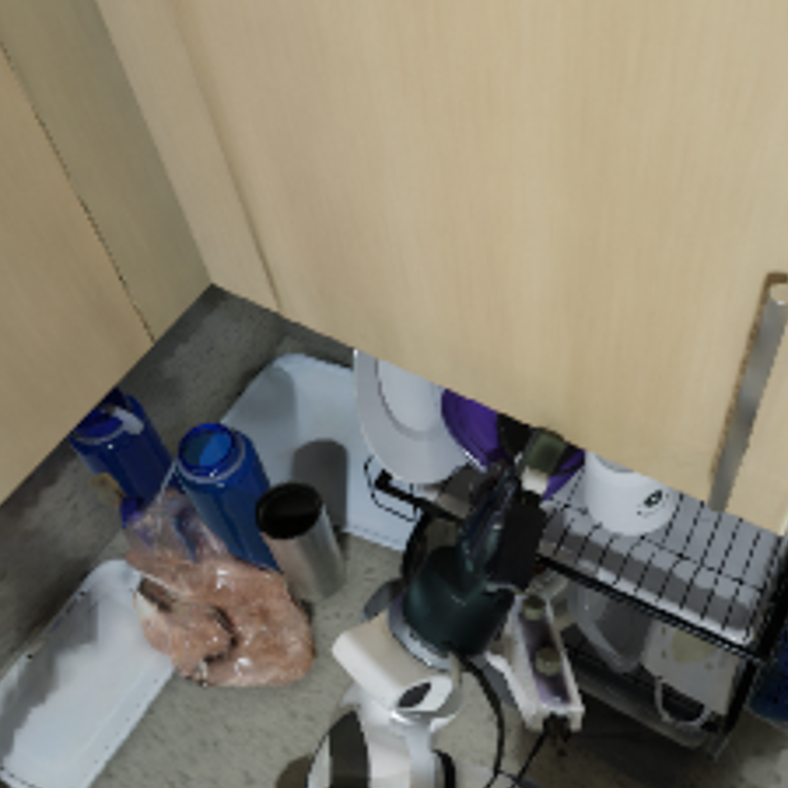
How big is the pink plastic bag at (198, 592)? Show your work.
Actual size ≈ 27.6 cm
Endpoints: (126, 520), (288, 682)
Size in pixels = √((288 - 126)² + (682 - 520)²) = 229 px
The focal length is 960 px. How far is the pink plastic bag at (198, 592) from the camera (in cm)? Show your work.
Distance = focal length × actual size / size in pixels = 960 × 27.6 / 229 = 115.7 cm
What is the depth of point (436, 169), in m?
0.533
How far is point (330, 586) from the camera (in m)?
1.219
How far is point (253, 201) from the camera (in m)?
0.660
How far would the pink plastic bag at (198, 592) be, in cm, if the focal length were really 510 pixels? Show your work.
Distance = focal length × actual size / size in pixels = 510 × 27.6 / 229 = 61.5 cm
